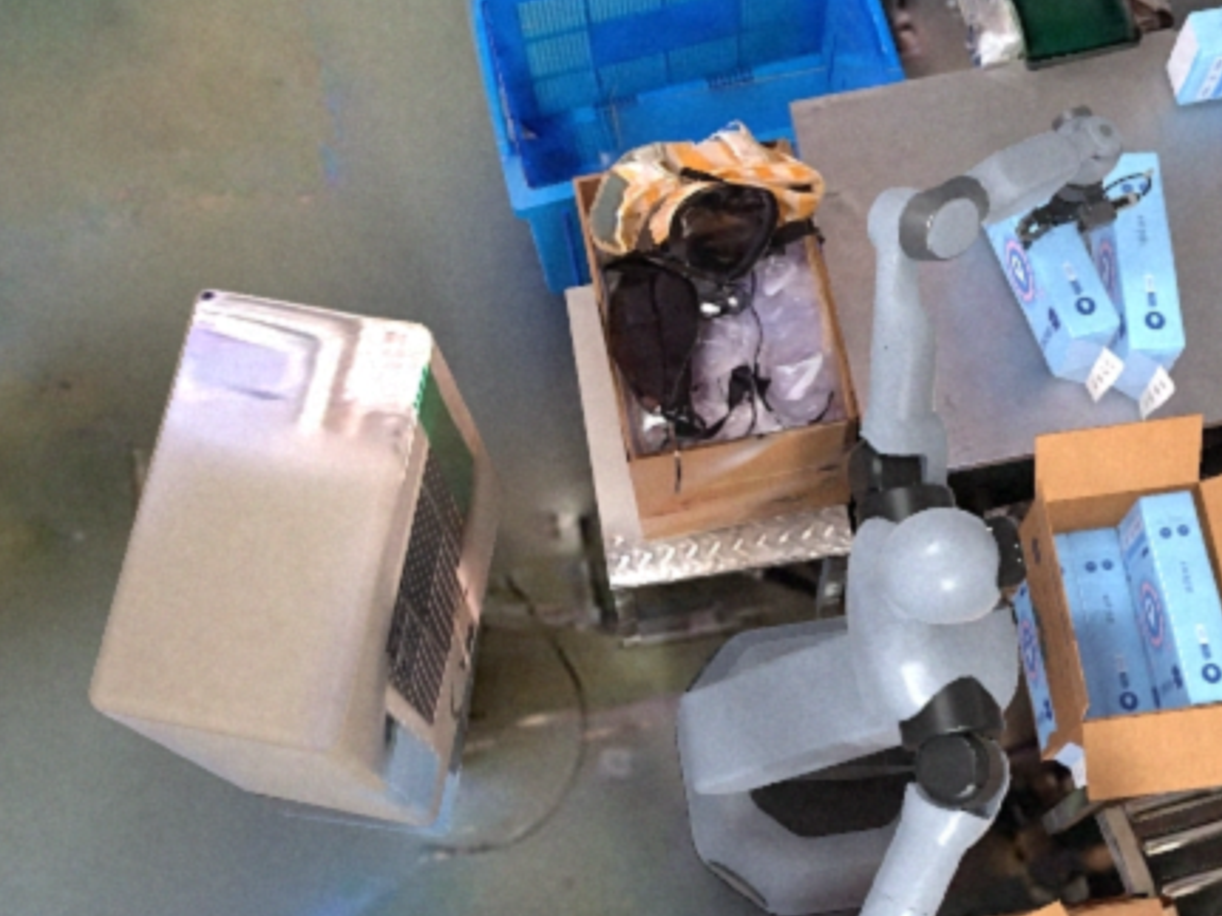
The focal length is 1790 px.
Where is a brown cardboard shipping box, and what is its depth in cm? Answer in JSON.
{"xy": [1141, 463], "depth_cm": 280.7}
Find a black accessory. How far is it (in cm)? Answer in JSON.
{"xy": [659, 341], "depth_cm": 289.2}
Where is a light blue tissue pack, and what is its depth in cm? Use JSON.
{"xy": [1110, 625], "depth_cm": 293.5}
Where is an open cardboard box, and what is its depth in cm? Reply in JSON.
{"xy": [817, 463], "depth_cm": 299.3}
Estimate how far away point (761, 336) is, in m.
2.929
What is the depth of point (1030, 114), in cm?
307.8
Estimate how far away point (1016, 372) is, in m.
2.928
